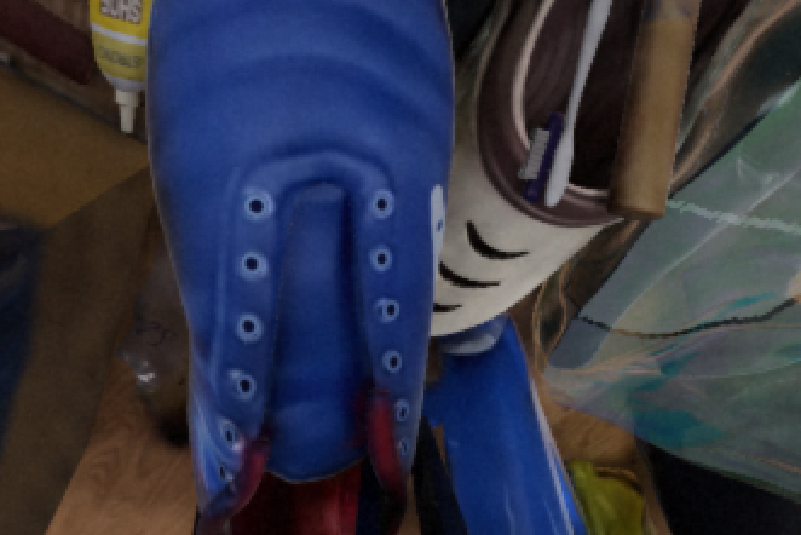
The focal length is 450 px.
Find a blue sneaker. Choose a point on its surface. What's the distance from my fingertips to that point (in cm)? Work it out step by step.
Where the fingertips would meet: pixel (396, 446), depth ≈ 18.7 cm
Blue sneaker: pixel (243, 52), depth ≈ 10.4 cm
Forward = object depth - fingertip depth = 10.4 - 18.7 = -8.3 cm
Right of the fingertips ≈ -4.1 cm
Down from the fingertips ≈ -12.1 cm
Total distance = sqrt(forward^2 + right^2 + down^2) = sqrt((-8.3)^2 + (-4.1)^2 + (-12.1)^2) = 15.2 cm
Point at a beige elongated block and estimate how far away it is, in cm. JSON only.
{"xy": [642, 107], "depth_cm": 17.7}
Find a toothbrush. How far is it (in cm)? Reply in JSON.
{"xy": [538, 163], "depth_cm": 17.6}
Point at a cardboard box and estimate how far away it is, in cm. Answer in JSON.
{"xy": [20, 269], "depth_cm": 12.6}
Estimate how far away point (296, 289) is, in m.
0.121
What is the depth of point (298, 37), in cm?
10.5
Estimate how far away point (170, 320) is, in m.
0.357
